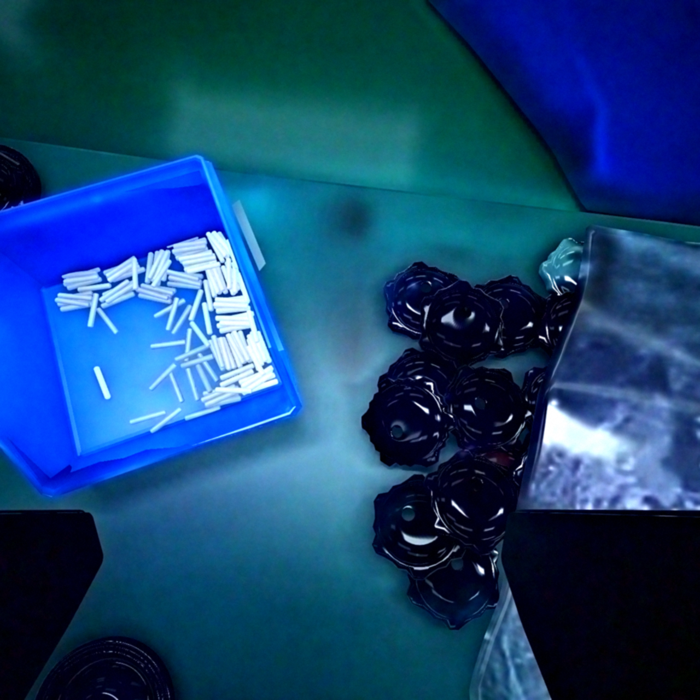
The camera's distance to the black scalloped disc at (454, 339) comes out to 274 mm.
The point at (169, 223) sits 287 mm from the camera.
The distance between the lens and the point at (431, 128) is 368 mm.
Seen from the camera, of the point at (450, 542) and the point at (149, 25) the further one is the point at (149, 25).
Relative to the camera, the point at (24, 394) sits at a depth of 242 mm.
The camera is separated from the point at (570, 89) by 355 mm.
From where the picture was taken, the point at (133, 384) is about 283 mm away.
